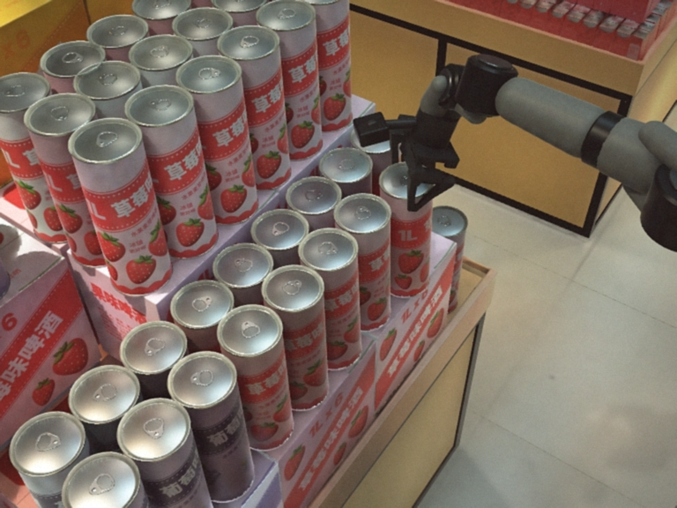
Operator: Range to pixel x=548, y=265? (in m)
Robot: 2.52
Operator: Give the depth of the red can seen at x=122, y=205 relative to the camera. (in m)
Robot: 0.89
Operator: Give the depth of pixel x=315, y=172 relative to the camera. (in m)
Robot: 1.20
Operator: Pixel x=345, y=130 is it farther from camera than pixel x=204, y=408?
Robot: yep
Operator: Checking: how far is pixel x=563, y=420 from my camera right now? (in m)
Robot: 2.13
